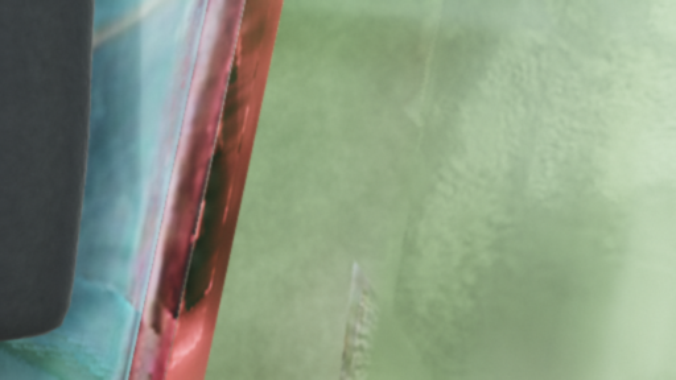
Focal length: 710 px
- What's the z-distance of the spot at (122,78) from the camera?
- It's 192 mm away.
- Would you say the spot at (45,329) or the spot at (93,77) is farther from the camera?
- The spot at (93,77), by depth.
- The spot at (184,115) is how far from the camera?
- Estimated at 185 mm.
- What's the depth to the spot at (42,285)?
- The spot at (42,285) sits about 159 mm away.
